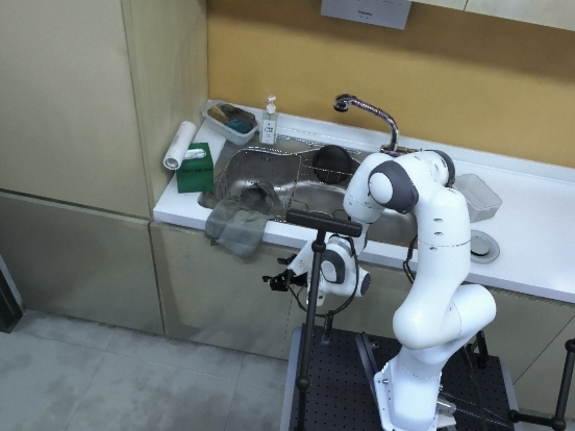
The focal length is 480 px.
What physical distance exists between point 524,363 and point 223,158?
55.35 inches

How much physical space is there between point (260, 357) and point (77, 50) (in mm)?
1485

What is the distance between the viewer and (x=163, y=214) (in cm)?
159.6

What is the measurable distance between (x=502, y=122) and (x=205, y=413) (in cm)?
166.2

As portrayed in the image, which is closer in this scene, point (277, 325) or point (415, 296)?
point (415, 296)

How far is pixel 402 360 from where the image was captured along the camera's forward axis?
1207 mm

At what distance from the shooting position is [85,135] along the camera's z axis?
1.43m

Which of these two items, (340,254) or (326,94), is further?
(326,94)

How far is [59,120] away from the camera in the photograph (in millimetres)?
1408

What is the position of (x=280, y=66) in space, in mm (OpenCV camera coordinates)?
(-25, -572, 1832)

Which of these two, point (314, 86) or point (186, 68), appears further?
point (314, 86)

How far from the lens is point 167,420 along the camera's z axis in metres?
1.95

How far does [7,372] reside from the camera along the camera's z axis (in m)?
2.03

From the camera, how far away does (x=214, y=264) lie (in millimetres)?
1749

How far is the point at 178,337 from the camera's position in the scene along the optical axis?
214.3cm

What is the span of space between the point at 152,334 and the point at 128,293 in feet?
1.11

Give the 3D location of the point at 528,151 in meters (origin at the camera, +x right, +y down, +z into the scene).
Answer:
(0.965, -0.257, 1.888)
